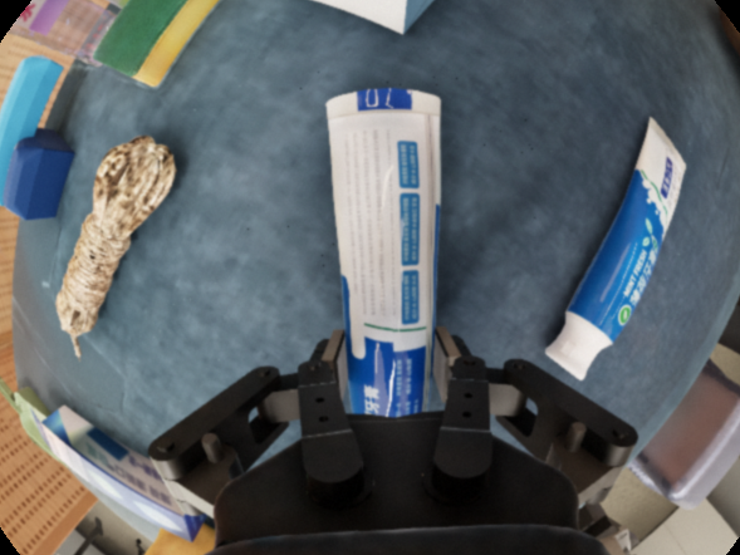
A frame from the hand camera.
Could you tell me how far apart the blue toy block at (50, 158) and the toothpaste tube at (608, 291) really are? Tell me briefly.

About 409 mm, straight-line.

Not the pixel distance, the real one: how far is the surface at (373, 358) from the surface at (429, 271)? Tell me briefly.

Roughly 44 mm in a straight line.

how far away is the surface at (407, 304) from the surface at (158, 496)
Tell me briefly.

Around 291 mm.

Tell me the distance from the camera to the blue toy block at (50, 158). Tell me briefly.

I'd say 138 mm.

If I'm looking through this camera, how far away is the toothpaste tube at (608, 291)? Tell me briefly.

I'd say 136 mm.

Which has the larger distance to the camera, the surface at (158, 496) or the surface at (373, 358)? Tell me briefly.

The surface at (158, 496) is farther.

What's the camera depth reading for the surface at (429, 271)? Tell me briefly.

Looks like 130 mm.

